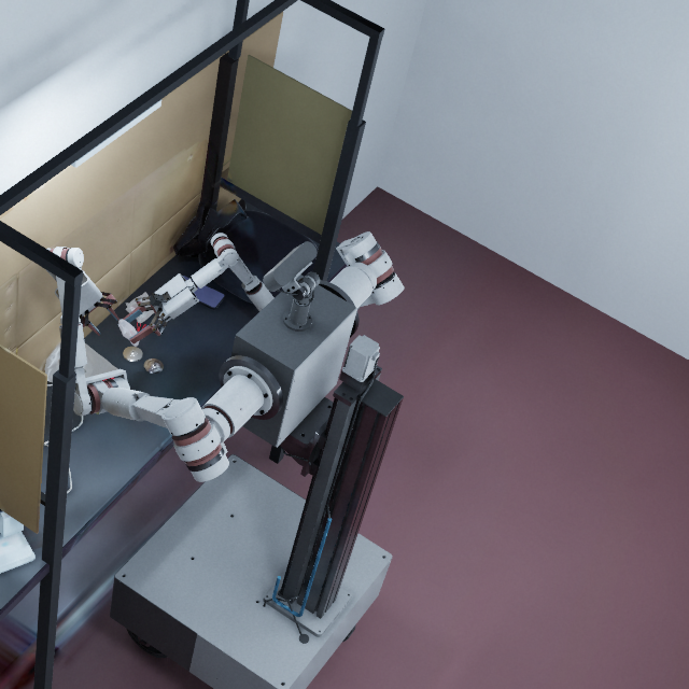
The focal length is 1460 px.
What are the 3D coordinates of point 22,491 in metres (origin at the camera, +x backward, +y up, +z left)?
(-3.355, -0.337, 0.738)

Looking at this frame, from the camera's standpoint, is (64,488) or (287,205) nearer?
(64,488)

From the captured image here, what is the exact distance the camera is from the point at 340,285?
11.645ft

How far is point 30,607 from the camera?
13.991ft

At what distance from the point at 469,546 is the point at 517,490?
309 mm

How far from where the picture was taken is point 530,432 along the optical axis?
16.728ft

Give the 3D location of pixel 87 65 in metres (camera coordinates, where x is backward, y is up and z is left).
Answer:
(-3.421, 0.652, 0.600)

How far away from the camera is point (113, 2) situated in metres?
3.377

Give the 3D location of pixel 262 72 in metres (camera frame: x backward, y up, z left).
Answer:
(-3.922, 0.728, 0.220)

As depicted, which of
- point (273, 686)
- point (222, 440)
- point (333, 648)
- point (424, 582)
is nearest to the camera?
point (222, 440)

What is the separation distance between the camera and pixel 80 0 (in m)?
3.250

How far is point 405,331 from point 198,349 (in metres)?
1.404

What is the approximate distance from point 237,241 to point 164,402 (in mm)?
1105

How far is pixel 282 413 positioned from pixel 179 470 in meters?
1.404

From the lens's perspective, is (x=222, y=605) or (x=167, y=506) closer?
(x=222, y=605)

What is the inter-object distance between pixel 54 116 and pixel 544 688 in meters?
2.247

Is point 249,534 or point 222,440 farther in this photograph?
point 249,534

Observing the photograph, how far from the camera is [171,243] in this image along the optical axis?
166.81 inches

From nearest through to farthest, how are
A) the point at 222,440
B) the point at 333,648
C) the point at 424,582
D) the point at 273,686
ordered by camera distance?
the point at 222,440, the point at 273,686, the point at 333,648, the point at 424,582

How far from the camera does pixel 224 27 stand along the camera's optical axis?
3.938 metres

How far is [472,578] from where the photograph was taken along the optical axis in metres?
4.626

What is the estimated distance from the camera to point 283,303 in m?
3.405

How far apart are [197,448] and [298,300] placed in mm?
417
